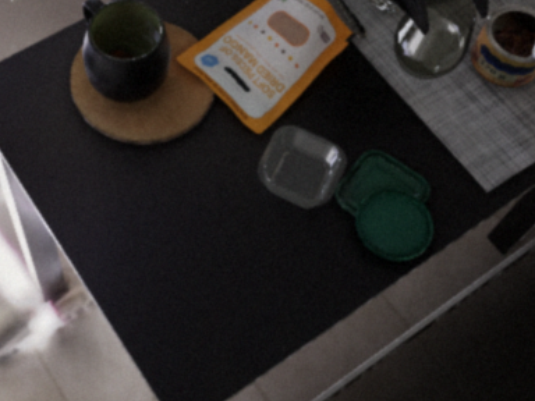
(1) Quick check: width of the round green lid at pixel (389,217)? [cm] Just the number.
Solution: 8.6
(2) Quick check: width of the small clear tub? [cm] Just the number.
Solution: 9.0
